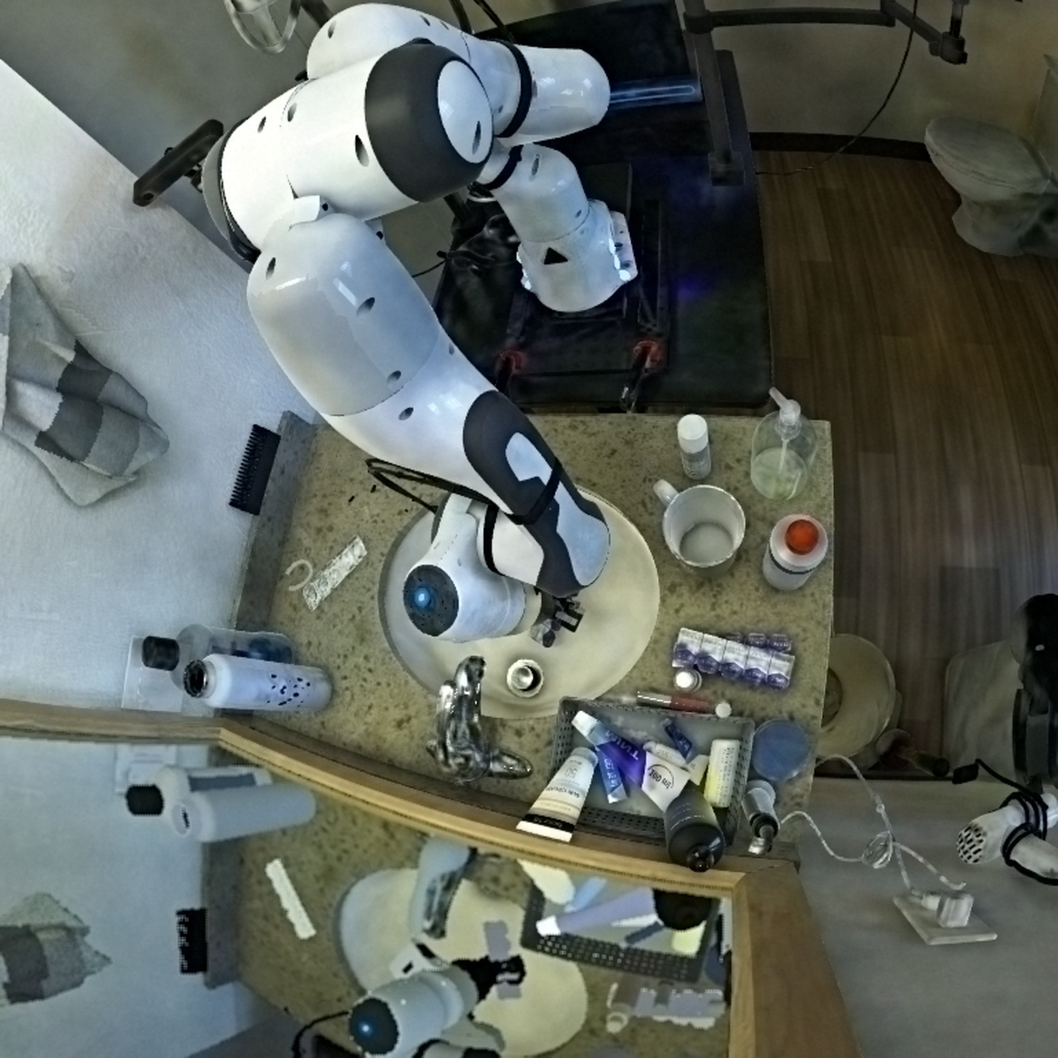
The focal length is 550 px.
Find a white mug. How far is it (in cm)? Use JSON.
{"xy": [715, 542], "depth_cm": 66.5}
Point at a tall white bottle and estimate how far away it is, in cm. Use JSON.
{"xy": [252, 679], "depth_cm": 64.7}
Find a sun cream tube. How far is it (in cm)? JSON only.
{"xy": [557, 816], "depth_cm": 54.1}
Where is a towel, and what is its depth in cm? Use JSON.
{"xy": [51, 415], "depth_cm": 45.6}
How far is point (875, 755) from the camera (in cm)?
117.7
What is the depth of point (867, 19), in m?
0.449
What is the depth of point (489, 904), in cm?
36.3
